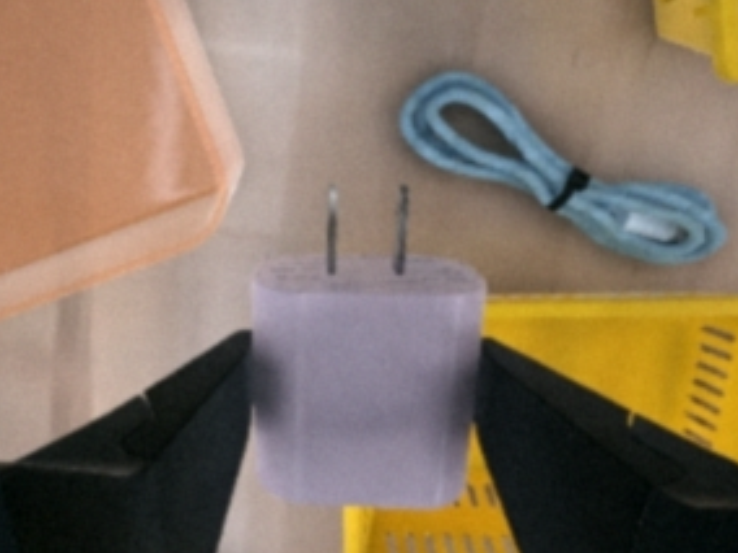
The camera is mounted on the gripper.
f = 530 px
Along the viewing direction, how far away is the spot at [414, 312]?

around 92 mm

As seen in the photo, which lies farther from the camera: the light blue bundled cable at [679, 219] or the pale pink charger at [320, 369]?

the light blue bundled cable

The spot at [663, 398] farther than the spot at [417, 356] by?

around 147 mm

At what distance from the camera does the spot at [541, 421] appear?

around 80 mm

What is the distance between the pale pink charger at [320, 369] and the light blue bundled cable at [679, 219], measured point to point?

around 162 mm

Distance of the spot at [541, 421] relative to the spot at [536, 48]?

around 161 mm

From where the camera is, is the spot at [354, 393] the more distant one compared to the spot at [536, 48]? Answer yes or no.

no

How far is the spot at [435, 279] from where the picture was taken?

around 100 mm

